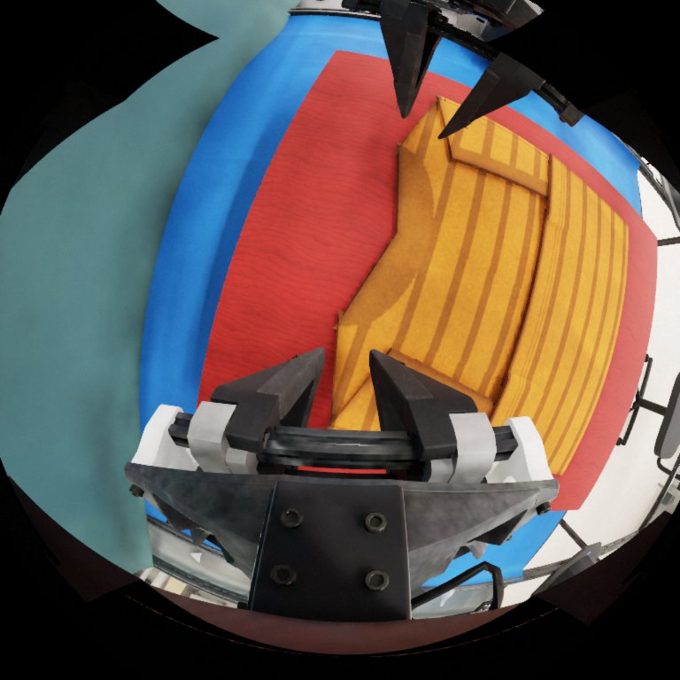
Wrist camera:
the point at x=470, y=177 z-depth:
6 in
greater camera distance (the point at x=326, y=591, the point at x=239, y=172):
The point at x=239, y=172
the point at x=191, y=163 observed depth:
10 in
